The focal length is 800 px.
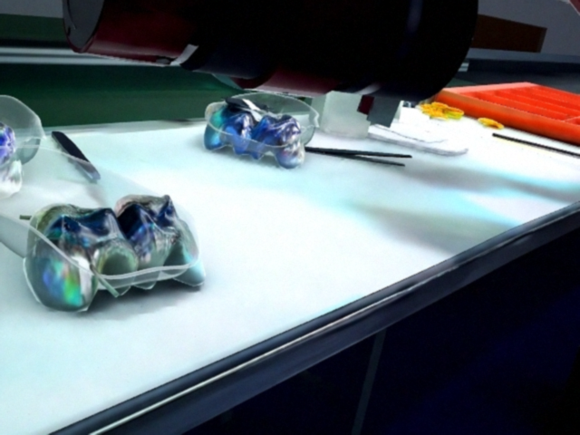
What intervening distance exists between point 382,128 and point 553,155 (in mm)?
268

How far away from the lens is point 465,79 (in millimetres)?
1871

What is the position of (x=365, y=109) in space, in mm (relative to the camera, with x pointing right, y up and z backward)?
(78, 111, -819)

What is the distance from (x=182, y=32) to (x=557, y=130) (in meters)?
1.04

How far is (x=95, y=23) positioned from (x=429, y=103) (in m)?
1.08

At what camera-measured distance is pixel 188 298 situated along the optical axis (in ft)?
1.40

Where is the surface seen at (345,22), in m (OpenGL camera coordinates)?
(0.019, 0.066, -0.272)

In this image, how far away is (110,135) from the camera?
0.72m

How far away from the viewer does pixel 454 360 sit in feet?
7.06

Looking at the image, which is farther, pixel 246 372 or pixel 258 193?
pixel 258 193

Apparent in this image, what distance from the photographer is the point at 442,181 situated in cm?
80.3

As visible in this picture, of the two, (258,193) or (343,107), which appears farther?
(343,107)

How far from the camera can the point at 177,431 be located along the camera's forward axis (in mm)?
354

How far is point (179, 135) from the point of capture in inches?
30.44

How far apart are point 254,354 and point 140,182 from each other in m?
0.25

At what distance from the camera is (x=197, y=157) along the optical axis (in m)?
0.71

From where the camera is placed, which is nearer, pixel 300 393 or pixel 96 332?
pixel 96 332
